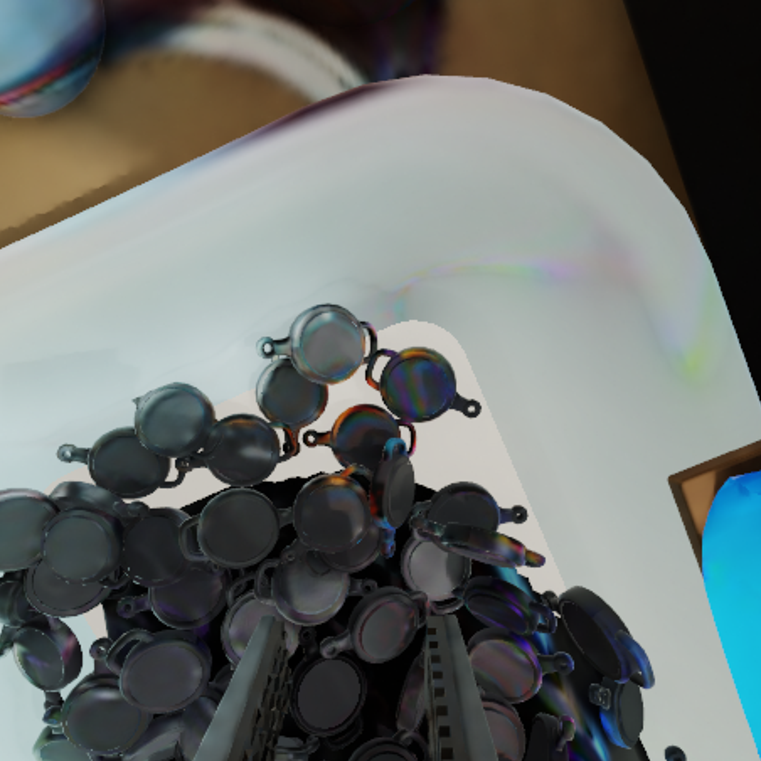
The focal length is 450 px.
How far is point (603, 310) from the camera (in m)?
0.102
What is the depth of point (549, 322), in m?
0.124
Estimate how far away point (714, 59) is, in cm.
12.3
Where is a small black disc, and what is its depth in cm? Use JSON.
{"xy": [90, 524], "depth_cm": 14.4}
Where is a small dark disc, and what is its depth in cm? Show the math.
Pixel: (399, 495)
Edge pixels: (380, 549), (402, 439)
Size in the image = √((402 − 380)² + (549 − 439)²) = 112 px
Real size ≈ 3.9 cm
Depth = focal length × real size / size in the image = 450 × 3.9 / 112 = 15.7 cm
